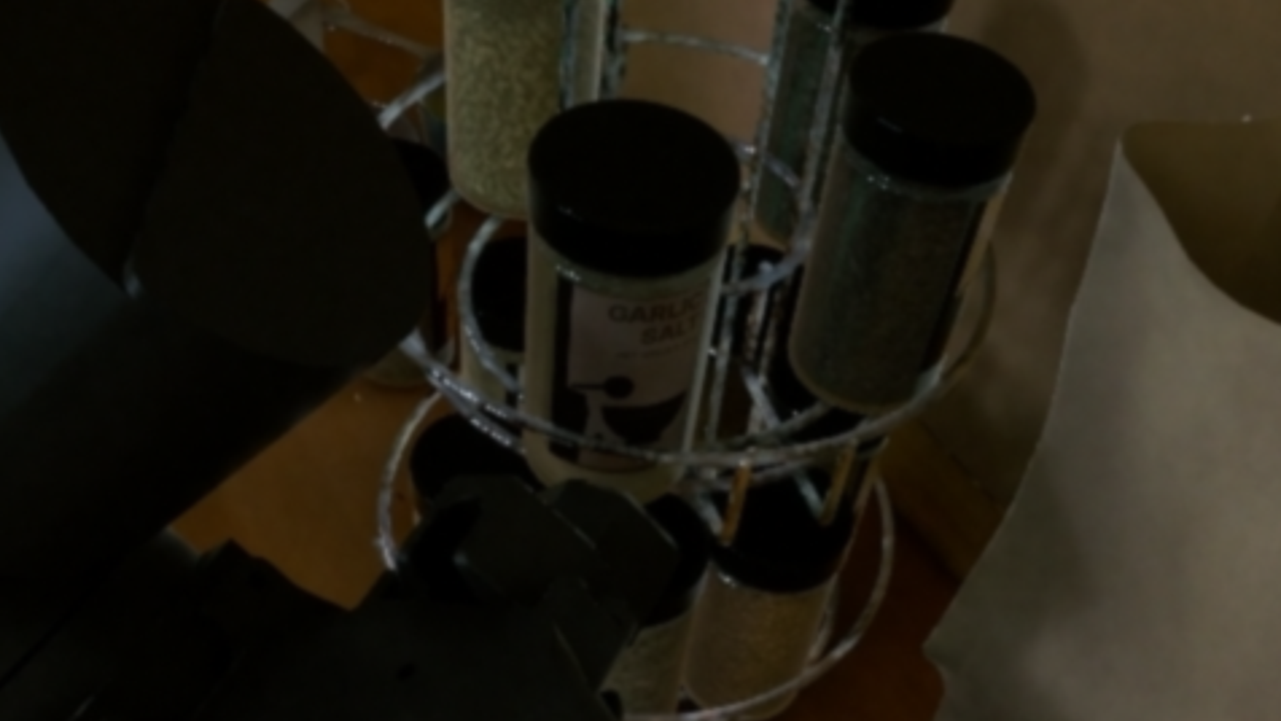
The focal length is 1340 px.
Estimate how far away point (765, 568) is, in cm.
38.4
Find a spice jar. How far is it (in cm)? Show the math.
Location: (870, 256)
Edges: (807, 257), (966, 302)
Apparent size = √((966 − 807)² + (302 − 257)²) = 165 px
Physical size ≈ 4.2 cm
Distance from the camera = focal length × physical size / apparent size = 1340 × 4.2 / 165 = 34.1 cm
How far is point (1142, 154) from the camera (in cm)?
24.0
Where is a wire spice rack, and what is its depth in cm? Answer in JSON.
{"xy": [714, 458], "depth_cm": 31.1}
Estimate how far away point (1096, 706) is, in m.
0.28
